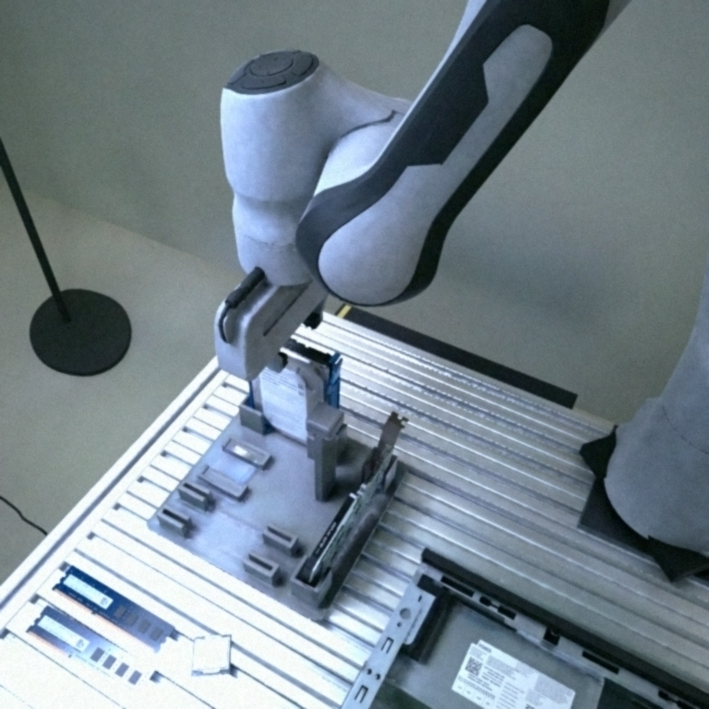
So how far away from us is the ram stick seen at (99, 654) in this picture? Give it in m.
Roughly 0.66 m.
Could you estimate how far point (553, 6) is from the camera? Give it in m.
Roughly 0.36 m.
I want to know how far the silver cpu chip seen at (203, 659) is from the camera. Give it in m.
Roughly 0.66 m.
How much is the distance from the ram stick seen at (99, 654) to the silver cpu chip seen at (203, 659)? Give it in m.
Roughly 0.10 m.
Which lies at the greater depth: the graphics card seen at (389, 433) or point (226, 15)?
Point (226, 15).
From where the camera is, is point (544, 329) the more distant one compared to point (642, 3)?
Yes.
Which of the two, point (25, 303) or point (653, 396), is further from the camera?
Point (25, 303).
